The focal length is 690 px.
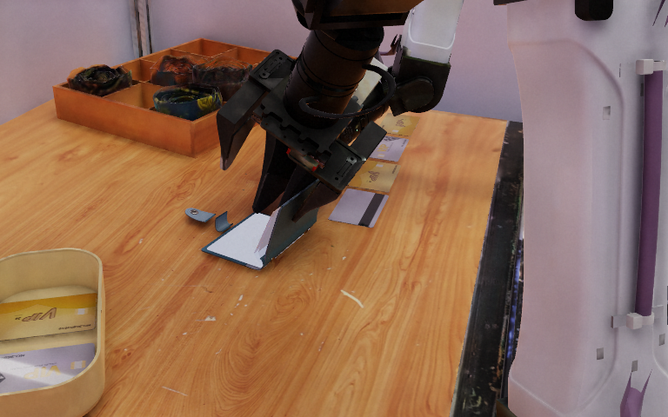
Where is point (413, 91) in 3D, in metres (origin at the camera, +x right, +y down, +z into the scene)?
(0.091, -0.134, 0.788)

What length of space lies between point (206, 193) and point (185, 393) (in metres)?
0.345

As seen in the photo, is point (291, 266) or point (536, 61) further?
point (291, 266)

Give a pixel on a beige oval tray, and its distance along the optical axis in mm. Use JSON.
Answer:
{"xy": [81, 264], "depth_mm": 643}

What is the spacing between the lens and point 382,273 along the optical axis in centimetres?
70.6

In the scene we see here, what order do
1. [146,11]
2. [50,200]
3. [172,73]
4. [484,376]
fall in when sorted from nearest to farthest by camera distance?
[484,376] < [50,200] < [172,73] < [146,11]

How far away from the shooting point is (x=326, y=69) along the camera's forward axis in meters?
0.563

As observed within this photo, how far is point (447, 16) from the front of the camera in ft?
2.530

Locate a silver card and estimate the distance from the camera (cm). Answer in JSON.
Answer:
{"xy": [355, 200], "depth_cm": 84.1}

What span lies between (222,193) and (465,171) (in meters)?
0.329

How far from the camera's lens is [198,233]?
76.0 centimetres

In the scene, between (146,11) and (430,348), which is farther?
(146,11)

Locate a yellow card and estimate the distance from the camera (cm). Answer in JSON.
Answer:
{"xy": [40, 321], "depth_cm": 60.2}

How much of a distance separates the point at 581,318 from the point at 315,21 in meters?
0.315

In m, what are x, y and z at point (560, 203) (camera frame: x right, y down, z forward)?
(0.096, -0.002, 0.292)

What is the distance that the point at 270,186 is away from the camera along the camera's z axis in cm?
79.7

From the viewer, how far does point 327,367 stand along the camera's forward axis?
577mm

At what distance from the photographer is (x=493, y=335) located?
0.646 m

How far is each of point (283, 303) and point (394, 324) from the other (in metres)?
0.107

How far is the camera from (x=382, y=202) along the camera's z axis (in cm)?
83.8
